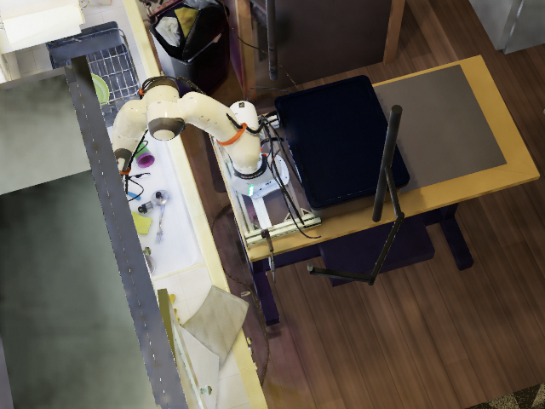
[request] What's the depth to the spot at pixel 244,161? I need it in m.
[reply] 3.01
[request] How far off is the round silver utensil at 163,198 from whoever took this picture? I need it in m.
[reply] 3.59
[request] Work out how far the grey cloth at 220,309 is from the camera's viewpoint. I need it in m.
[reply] 3.16
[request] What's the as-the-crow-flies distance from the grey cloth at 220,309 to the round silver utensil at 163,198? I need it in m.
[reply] 0.65
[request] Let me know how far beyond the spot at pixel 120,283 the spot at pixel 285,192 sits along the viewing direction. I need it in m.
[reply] 1.25
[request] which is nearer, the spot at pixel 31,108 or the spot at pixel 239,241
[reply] spot at pixel 31,108
